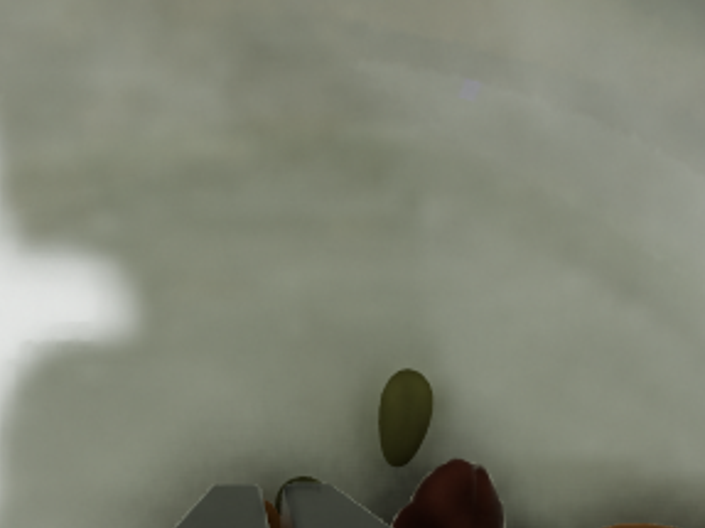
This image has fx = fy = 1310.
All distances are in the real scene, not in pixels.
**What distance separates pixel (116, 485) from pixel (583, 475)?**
~4.4 centimetres

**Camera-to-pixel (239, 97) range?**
~11.7 centimetres

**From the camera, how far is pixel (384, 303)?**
~12.6 centimetres

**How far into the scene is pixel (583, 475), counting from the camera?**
~12.7 centimetres

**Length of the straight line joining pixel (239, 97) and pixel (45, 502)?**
~4.2 centimetres

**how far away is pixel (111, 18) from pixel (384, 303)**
~3.8 centimetres

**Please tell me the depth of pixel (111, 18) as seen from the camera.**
~10.8 centimetres

